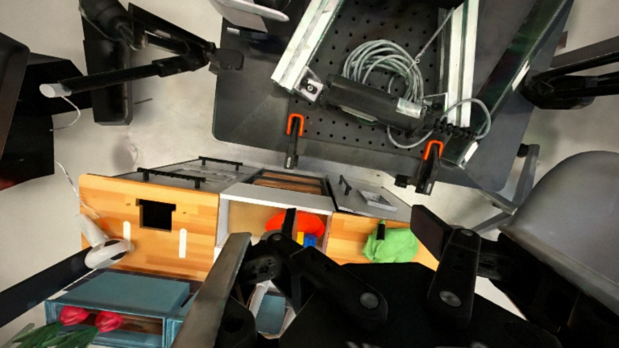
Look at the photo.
1. how far ahead of the gripper tips is the spot at column 418, row 167 along its axis
Round it.
about 25 centimeters
2. To get the spot at column 491, row 126 straight ahead of the gripper, up or down in its camera view?
up
3. How far forward, along the gripper's axis, is the spot at column 491, row 126 from the tips of the jaws? Round it.
about 26 centimeters
